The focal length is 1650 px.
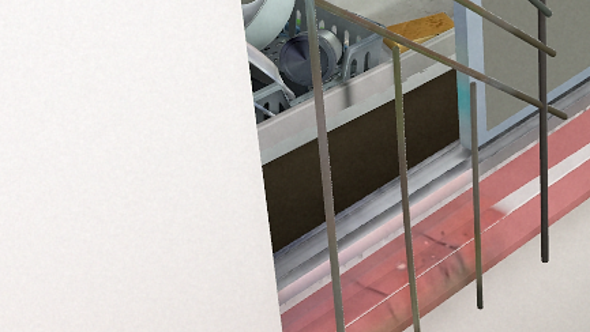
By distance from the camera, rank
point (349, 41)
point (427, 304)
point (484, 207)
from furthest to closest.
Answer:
point (349, 41)
point (484, 207)
point (427, 304)

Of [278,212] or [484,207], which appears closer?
[484,207]

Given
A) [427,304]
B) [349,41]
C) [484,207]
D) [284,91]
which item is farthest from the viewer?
[349,41]

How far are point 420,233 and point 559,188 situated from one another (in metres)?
0.211

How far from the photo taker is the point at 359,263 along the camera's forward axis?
6.821 ft

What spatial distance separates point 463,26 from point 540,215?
0.873 feet

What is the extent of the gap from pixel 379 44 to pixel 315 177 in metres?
0.227

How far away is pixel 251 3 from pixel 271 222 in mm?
341

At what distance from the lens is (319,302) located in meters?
2.020

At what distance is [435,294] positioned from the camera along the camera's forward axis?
204.1 centimetres

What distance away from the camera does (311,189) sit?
8.231 ft

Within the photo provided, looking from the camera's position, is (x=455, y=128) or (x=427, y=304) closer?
(x=427, y=304)

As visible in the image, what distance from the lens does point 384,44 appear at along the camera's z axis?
2.653 metres

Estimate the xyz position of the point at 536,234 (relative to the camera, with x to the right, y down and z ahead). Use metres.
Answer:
(0.313, 0.089, 2.151)

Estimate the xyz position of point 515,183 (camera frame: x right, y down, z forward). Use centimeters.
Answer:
(29.4, 2.3, 220.6)

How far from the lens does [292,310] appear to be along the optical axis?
2.009m

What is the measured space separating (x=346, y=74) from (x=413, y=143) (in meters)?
0.193

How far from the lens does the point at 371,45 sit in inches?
98.76

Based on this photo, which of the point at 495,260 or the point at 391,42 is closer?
the point at 495,260

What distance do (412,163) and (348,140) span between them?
0.530 ft

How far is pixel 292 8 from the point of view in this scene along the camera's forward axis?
8.549 ft

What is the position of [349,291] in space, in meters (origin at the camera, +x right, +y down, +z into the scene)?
(0.067, 0.155, 2.035)

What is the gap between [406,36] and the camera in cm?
262.2
